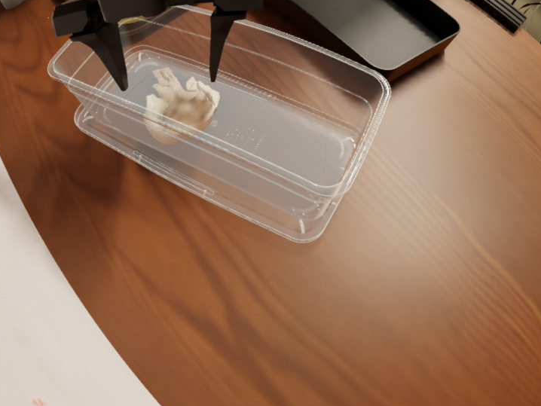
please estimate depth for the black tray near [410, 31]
459 millimetres.
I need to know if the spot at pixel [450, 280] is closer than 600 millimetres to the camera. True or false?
True.
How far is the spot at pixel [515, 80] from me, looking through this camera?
442 millimetres.
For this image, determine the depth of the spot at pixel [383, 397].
294 millimetres.
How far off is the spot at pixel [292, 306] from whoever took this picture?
327 millimetres.
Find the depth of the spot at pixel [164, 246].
346 millimetres.
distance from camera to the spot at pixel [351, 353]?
310 millimetres.
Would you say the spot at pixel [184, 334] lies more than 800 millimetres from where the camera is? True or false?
False.
